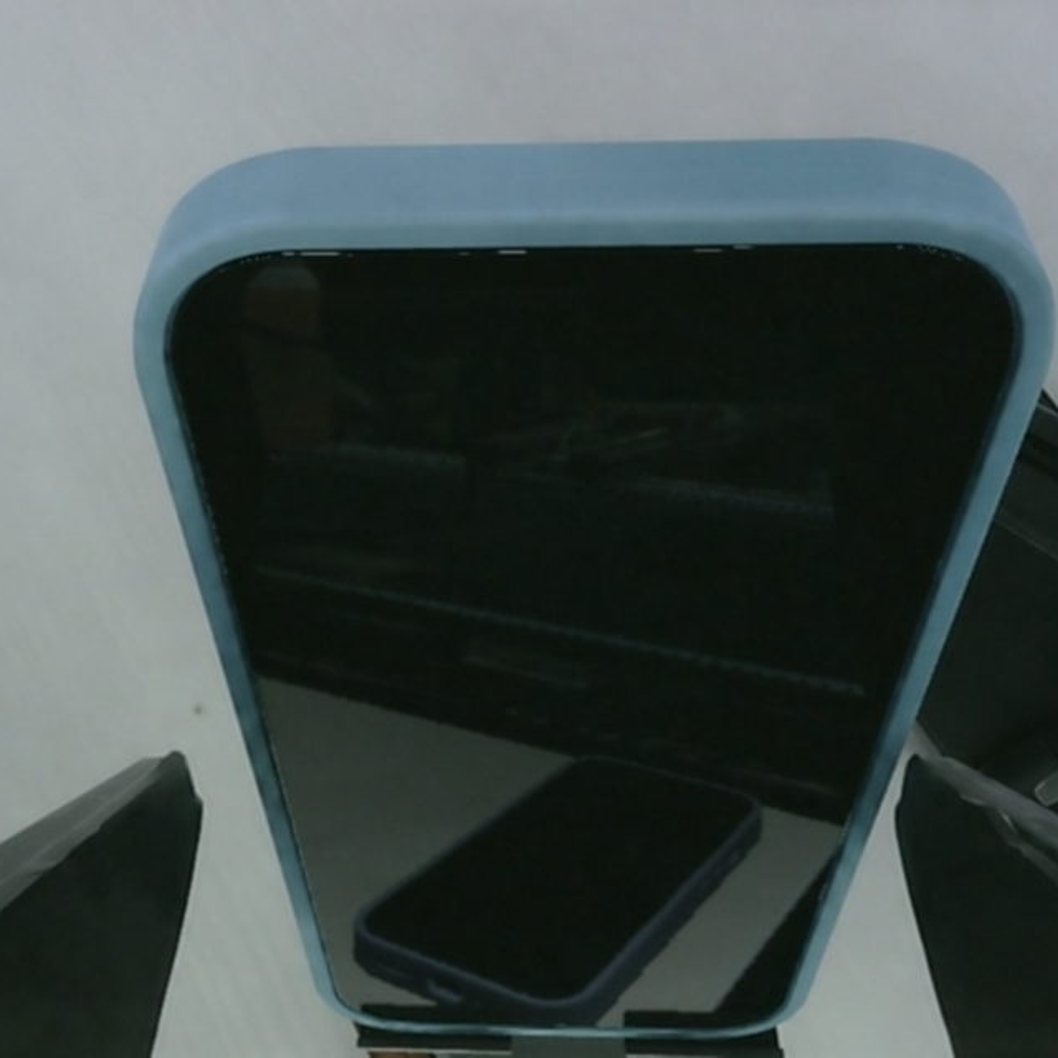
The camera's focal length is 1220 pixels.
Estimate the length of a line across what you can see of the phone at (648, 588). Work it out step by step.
Physical size ≈ 7.5 cm
Edge pixels: (201, 596), (966, 584)
Size in pixels = √((966 - 201)² + (596 - 584)²) = 765 px
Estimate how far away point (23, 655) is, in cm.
28.7
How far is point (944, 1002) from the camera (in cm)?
13.1
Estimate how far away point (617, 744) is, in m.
0.14
